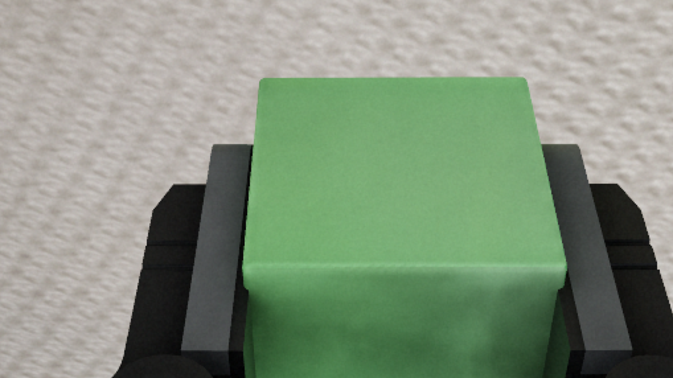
Query: Tell me if the spot at x=72, y=23 is beyond 20 centimetres from the camera.
Result: Yep.
Query: distance camera the spot at x=217, y=287
Measure in cm.
Result: I'd say 12.7 centimetres.
Query: How far is the spot at x=532, y=216 to the spot at x=123, y=171, in cm?
Result: ~22.7 centimetres
Query: what is distance of the spot at x=335, y=259 to the camera
Measure in cm.
Result: The depth is 12.5 centimetres.
Query: What's the camera depth reading for the spot at x=105, y=368, in cm?
Result: Roughly 40.1 centimetres.
Query: How far away from the viewer does the spot at x=532, y=216 sit, in cm?
Result: Its depth is about 13.0 centimetres.
